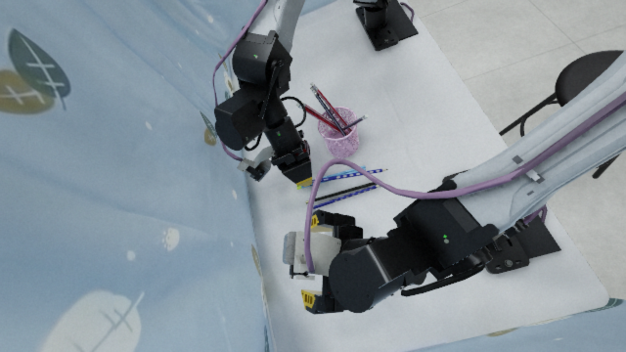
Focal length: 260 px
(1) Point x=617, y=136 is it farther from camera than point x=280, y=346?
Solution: no
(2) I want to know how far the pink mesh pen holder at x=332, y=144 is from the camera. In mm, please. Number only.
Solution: 585
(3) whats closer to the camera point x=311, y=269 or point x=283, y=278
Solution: point x=311, y=269
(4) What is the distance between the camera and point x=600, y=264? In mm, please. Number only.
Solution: 1022
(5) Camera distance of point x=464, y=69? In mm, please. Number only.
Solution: 1517
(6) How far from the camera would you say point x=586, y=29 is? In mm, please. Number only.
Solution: 1433
